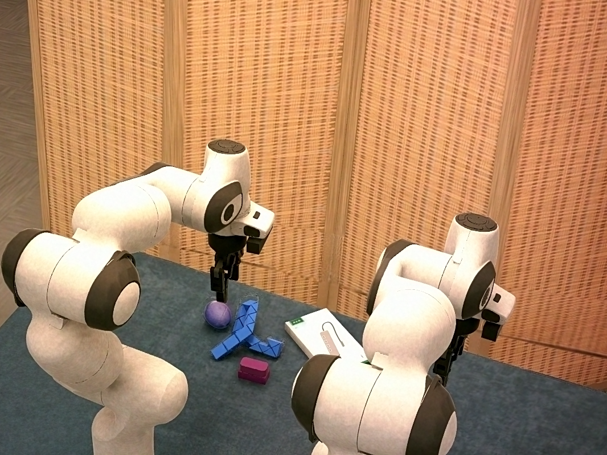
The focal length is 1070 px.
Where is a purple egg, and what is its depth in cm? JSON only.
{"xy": [217, 320], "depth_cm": 244.2}
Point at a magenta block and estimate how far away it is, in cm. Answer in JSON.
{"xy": [253, 368], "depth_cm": 231.6}
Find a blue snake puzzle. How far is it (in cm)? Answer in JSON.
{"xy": [240, 327], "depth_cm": 244.8}
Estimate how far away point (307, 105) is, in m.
2.924
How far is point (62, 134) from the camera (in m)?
3.136
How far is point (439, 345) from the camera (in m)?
1.428
